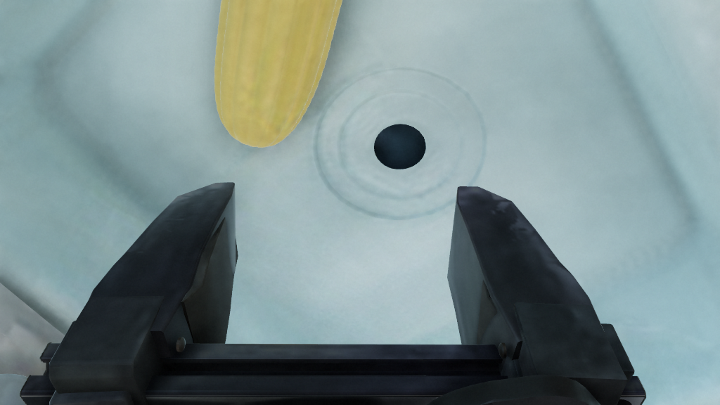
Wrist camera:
Question: Lateral offset, tool tip to pixel (141, 125) (mm)?
Answer: 75 millimeters to the left

Question: Is the closest approach of the TCP's axis to pixel (22, 250) within 46 millimeters?
Answer: no

Question: How far is pixel (453, 201) in front of your fingers, counting only the gripper's forward direction (mm)?
Answer: around 57 millimeters

Question: How far across, left or right, is pixel (453, 201) from the jaws (mm)?
Answer: 38 millimeters to the right

Question: What's the distance to pixel (22, 250) from the camera position (mm)?
Answer: around 154 millimeters

Question: How far must I push the gripper forward so the fingertips line up with pixel (141, 125) (mm)?
Answer: around 67 millimeters

